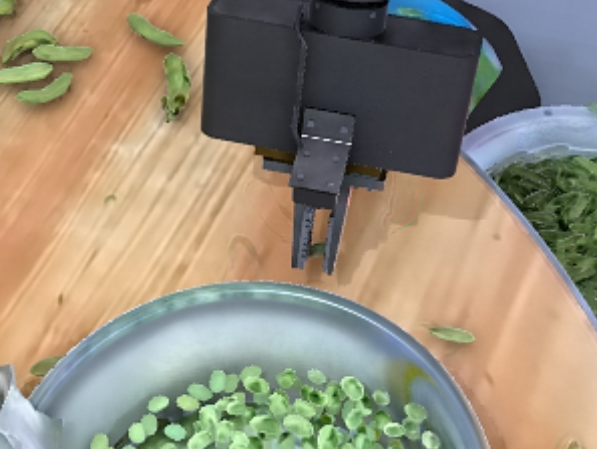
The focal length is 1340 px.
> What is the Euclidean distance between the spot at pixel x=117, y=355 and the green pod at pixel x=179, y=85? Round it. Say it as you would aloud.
twenty-four centimetres
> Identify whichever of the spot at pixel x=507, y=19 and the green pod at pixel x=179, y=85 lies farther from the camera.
the spot at pixel x=507, y=19
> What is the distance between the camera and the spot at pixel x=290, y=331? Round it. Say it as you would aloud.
seventy-three centimetres
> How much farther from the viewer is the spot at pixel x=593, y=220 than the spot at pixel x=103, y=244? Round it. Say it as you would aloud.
sixty-seven centimetres
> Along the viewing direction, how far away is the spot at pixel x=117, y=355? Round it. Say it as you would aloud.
seventy-one centimetres
